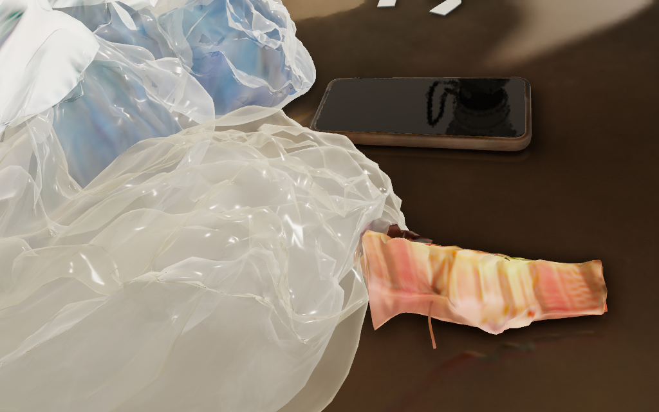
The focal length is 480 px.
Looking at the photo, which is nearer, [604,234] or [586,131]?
[604,234]

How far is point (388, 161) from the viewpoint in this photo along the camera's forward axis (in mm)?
350

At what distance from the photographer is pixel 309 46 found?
1.621 feet

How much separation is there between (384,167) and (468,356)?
15.3 centimetres

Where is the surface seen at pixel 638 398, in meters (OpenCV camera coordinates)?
(0.138, 0.086, 0.212)

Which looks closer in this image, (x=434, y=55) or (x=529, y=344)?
(x=529, y=344)

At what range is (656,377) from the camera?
0.217 metres

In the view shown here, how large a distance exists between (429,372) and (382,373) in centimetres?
2.3

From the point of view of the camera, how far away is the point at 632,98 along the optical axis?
0.356 m

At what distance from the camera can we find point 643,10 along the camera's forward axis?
440 millimetres

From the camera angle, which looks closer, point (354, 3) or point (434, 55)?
point (434, 55)

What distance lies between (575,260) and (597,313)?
0.128 feet

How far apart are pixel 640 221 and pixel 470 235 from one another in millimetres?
96

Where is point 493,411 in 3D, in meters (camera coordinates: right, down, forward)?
(0.075, 0.094, 0.218)

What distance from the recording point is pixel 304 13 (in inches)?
21.81

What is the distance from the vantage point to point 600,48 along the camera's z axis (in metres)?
0.408

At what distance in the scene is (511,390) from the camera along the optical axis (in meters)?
0.223

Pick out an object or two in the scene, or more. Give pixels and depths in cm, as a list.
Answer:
- black phone (502, 117): 34.7 cm
